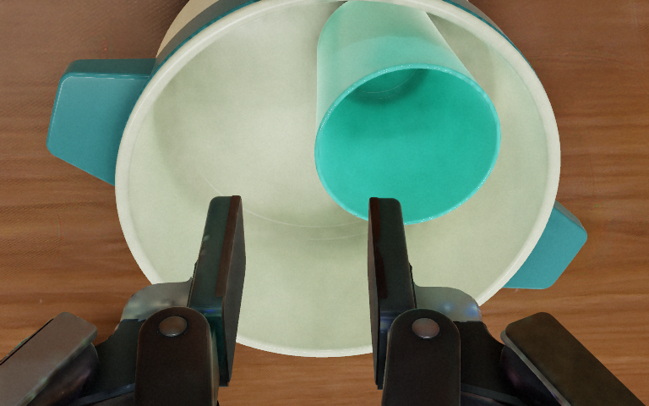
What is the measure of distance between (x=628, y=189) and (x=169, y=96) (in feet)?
0.59

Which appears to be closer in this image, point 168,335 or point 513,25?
point 168,335

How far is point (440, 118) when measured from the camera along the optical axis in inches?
8.60

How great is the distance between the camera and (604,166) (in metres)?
0.27

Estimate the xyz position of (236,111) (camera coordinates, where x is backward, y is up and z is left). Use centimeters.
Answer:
(-24.4, 3.1, 3.0)

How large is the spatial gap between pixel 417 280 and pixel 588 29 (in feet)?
0.34

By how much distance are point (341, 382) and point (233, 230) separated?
207mm

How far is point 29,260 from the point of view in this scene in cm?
27.8

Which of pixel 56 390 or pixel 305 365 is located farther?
pixel 305 365

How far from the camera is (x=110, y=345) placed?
0.404ft

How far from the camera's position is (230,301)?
0.453 ft

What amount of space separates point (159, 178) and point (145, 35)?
0.152ft

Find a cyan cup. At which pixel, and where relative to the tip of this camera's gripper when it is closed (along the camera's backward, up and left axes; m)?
[378, 98], offset (-0.079, 0.042, -0.023)

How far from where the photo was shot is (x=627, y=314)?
0.32 m

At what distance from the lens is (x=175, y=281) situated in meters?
0.22

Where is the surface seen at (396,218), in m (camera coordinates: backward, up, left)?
(-0.149, -0.003, -0.015)

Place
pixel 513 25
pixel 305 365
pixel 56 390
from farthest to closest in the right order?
pixel 305 365 > pixel 513 25 > pixel 56 390

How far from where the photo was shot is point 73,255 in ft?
0.91
